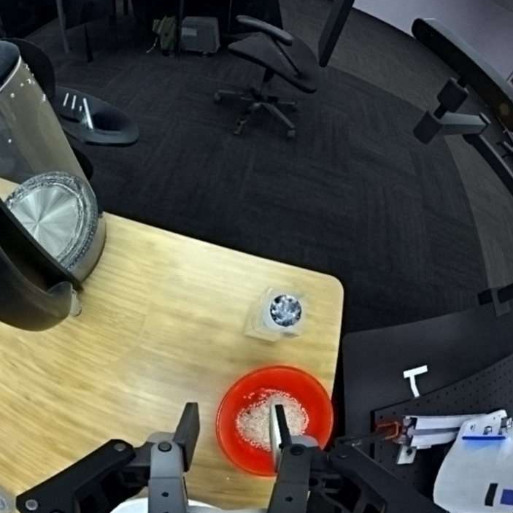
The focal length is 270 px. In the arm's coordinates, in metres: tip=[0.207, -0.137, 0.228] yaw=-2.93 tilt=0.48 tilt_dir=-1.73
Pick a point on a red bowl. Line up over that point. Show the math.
Red bowl: at (259, 464)
Where the gripper would land: (215, 392)
Offset right in the image ≈ 0.038 m
Offset up in the image ≈ -0.072 m
Image right, in the arm's axes = (cos(yaw), sin(yaw)) = (cos(-2.93), sin(-2.93)) = (-0.978, -0.210)
Image up, in the arm's axes = (-sin(yaw), cos(yaw)) = (0.210, -0.978)
Move = offset right × image right + offset up × image up = 0.038 × (-0.978, -0.210) + (-0.072) × (0.210, -0.978) = (-0.052, 0.062) m
Target = tip + move = (0.207, -0.137) + (-0.052, 0.062) = (0.155, -0.075) m
Distance to move = √((-0.052)² + 0.062²) = 0.081 m
Already lined up (within 0.02 m)? 0.081 ≥ 0.02, so no
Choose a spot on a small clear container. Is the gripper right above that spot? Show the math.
Small clear container: at (275, 311)
Where the gripper would land: (215, 392)
Offset right in the image ≈ 0.042 m
Offset up in the image ≈ 0.075 m
Image right, in the arm's axes = (cos(yaw), sin(yaw)) = (cos(-2.93), sin(-2.93)) = (-0.978, -0.210)
Image up, in the arm's axes = (-sin(yaw), cos(yaw)) = (0.210, -0.978)
Move = offset right × image right + offset up × image up = 0.042 × (-0.978, -0.210) + 0.075 × (0.210, -0.978) = (-0.025, -0.082) m
Target = tip + move = (0.207, -0.137) + (-0.025, -0.082) = (0.182, -0.219) m
Distance to move = √((-0.025)² + (-0.082)²) = 0.086 m
Lined up (within 0.02 m)? 0.086 ≥ 0.02, so no
